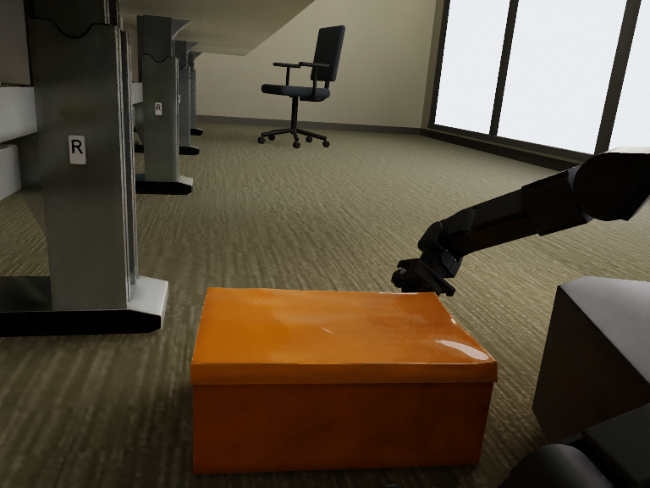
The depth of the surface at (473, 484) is 27.9 inches.
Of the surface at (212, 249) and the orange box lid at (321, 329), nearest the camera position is the orange box lid at (321, 329).
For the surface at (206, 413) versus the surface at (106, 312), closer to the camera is the surface at (206, 413).
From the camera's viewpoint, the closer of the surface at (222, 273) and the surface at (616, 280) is the surface at (616, 280).
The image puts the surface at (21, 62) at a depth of 50.2 inches.
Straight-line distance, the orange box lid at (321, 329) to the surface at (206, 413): 7.6 inches.
